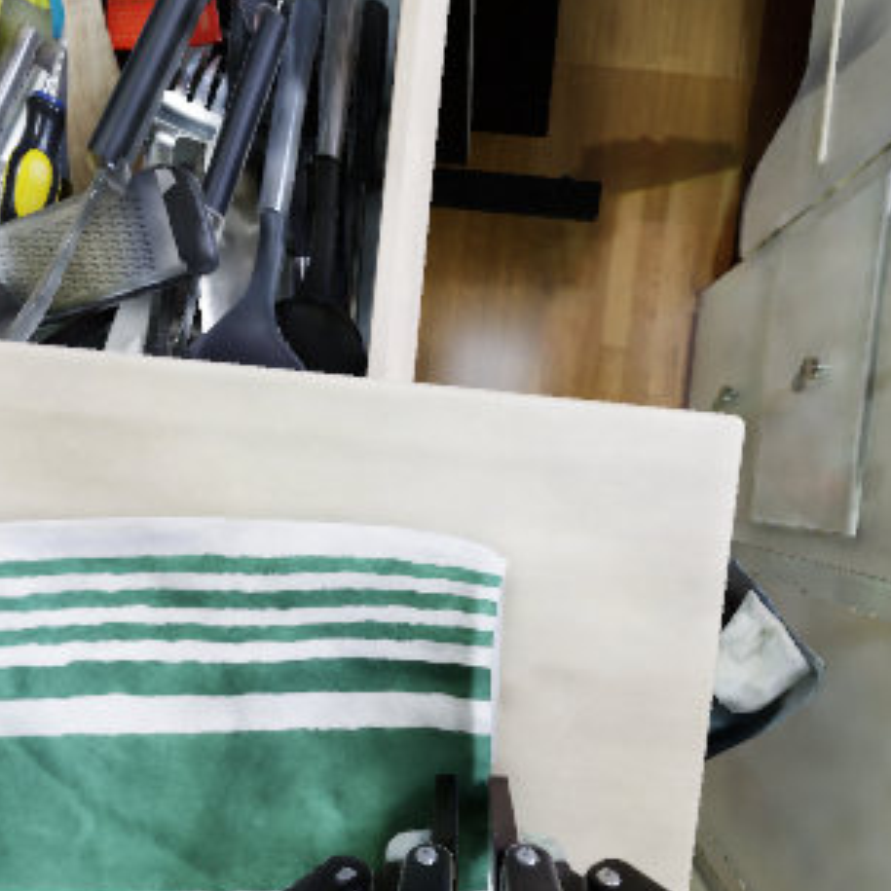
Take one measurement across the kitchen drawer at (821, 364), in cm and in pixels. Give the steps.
Physical span ~ 45.5 cm
Edge pixels: (802, 528), (841, 204)
Span in pixels = sqrt((841 - 802)**2 + (528 - 204)**2) = 326 px
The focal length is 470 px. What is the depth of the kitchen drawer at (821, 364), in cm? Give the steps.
Distance = focal length * physical span / span in pixels = 470 * 45.5 / 326 = 65.6 cm
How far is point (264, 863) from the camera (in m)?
0.157
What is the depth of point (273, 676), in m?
0.155
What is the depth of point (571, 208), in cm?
95.0
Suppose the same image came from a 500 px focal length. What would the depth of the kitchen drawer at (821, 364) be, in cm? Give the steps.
Distance = focal length * physical span / span in pixels = 500 * 45.5 / 326 = 69.8 cm
